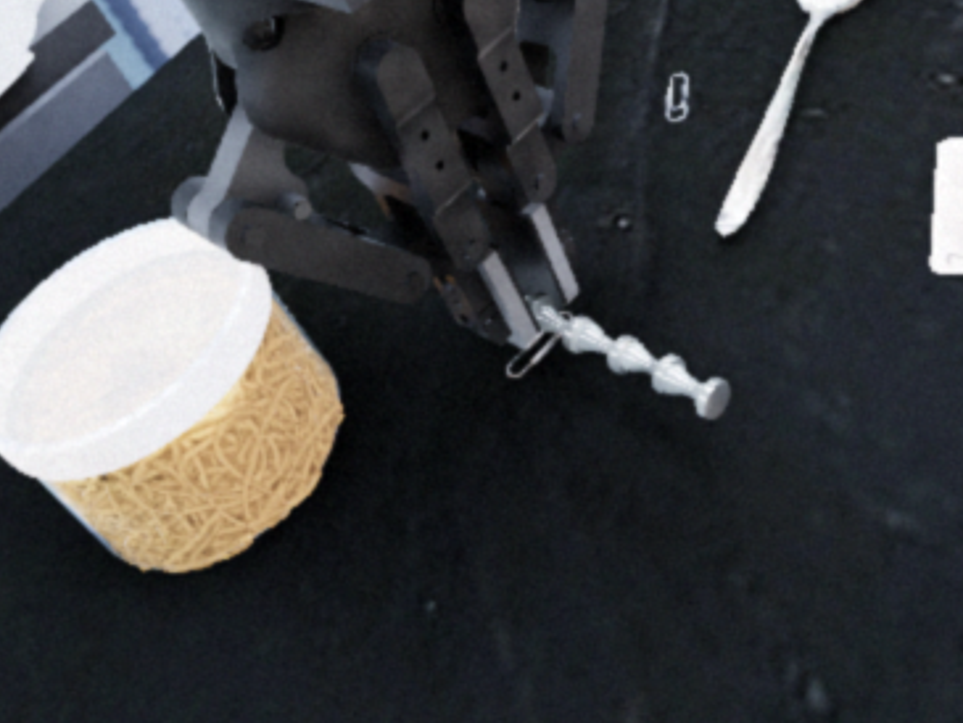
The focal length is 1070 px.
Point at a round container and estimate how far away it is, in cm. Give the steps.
Position in the image: (220, 473)
Edge pixels: (103, 543), (327, 364)
Span in the image = sqrt((327 - 103)^2 + (543 - 364)^2) = 287 px
Physical span ≈ 7.9 cm
Depth = focal length * physical span / span in the image = 1070 * 7.9 / 287 = 29.5 cm
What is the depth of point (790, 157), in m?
0.349
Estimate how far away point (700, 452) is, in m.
0.279
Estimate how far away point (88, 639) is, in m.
0.300
